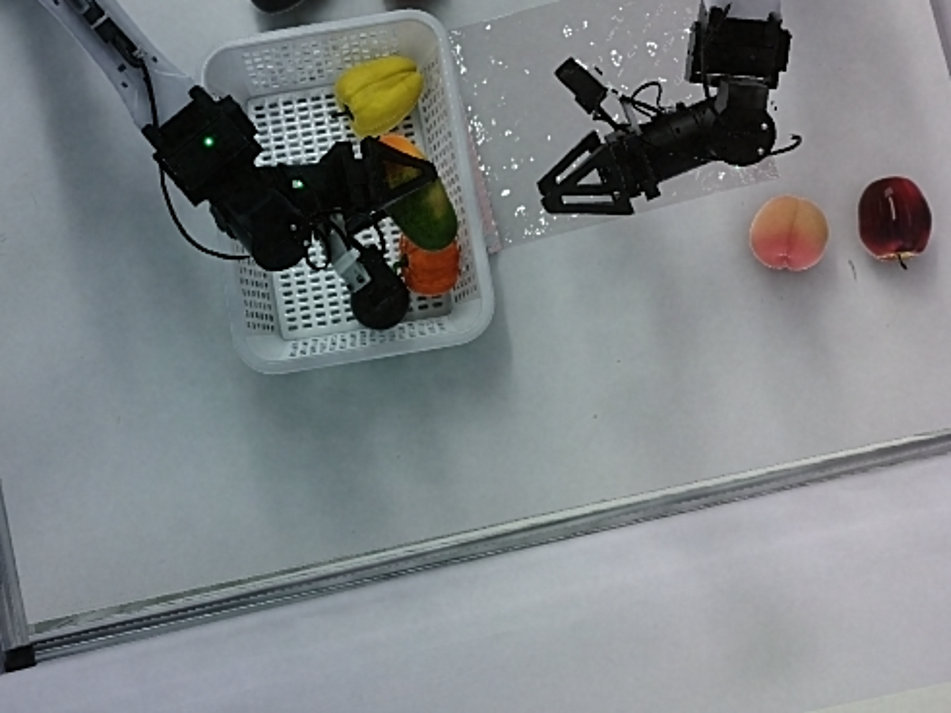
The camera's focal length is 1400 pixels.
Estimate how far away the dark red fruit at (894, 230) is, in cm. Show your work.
True span ≈ 8.9 cm
Opposite edges: (894, 176), (894, 261)
Span in the image = 261 - 176 = 85 px
Distance from the camera = focal length × true span / span in the image = 1400 × 8.9 / 85 = 146.6 cm
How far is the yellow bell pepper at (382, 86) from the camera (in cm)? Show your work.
True span ≈ 9.1 cm
Opposite edges: (348, 120), (409, 60)
Span in the image = √((409 - 348)² + (120 - 60)²) = 86 px
Distance from the camera = focal length × true span / span in the image = 1400 × 9.1 / 86 = 148.1 cm
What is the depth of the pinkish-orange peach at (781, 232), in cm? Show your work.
True span ≈ 7.8 cm
Opposite edges: (750, 232), (828, 232)
Span in the image = 828 - 750 = 78 px
Distance from the camera = focal length × true span / span in the image = 1400 × 7.8 / 78 = 140.0 cm
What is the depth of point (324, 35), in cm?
144.7
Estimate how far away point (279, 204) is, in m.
1.199
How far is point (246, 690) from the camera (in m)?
0.926
